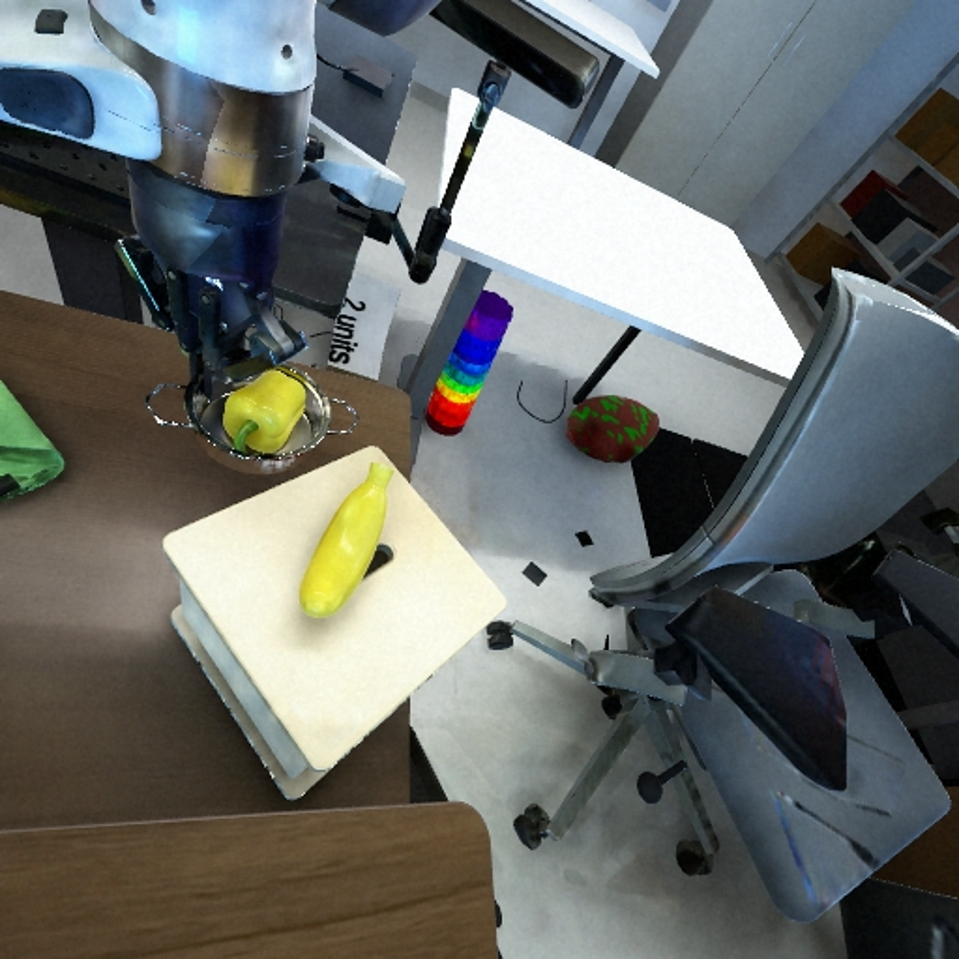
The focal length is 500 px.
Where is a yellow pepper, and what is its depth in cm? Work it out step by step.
Pixel: (280, 403)
Endpoints: (232, 394), (291, 430)
Span in the image = √((291 − 232)² + (430 − 394)²) = 69 px
Physical span ≈ 4.8 cm
Distance = focal length × physical span ÷ span in the image = 500 × 4.8 ÷ 69 = 34.8 cm
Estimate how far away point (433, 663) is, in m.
0.288
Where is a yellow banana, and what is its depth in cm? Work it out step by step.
Pixel: (345, 527)
Endpoints: (312, 616), (387, 466)
Span in the image = √((387 − 312)² + (616 − 466)²) = 168 px
Physical span ≈ 9.5 cm
Distance = focal length × physical span ÷ span in the image = 500 × 9.5 ÷ 168 = 28.3 cm
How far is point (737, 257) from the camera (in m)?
1.253
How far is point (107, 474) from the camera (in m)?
0.383
